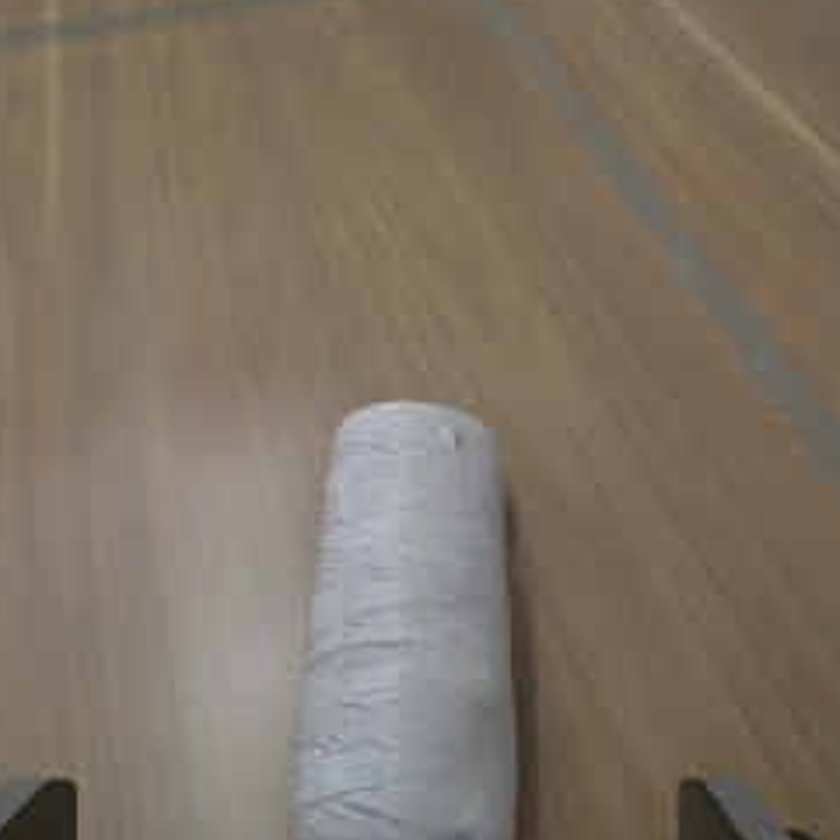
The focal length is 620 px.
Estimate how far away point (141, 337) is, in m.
0.234
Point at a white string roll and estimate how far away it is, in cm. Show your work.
Location: (421, 502)
Edge pixels: (305, 635), (510, 635)
Size in the image = 510 - 305 = 205 px
Real size: about 4.7 cm
Distance = focal length * real size / size in the image = 620 * 4.7 / 205 = 14.2 cm
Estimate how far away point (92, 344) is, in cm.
23.2
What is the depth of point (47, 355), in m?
0.230
